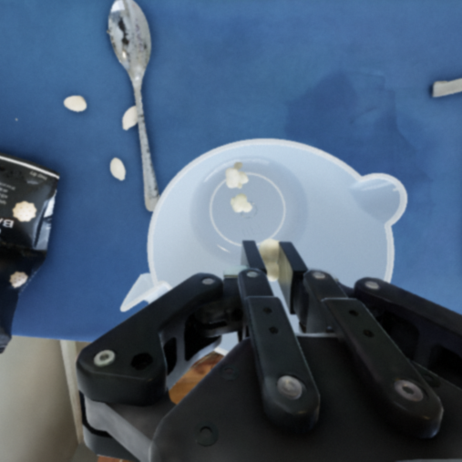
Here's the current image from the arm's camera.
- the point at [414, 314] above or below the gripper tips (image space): below
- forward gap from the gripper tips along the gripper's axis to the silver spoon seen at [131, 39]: 119 mm
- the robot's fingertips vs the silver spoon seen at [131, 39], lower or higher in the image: lower
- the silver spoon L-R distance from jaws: 99 mm left
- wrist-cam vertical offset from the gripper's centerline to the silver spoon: 140 mm up
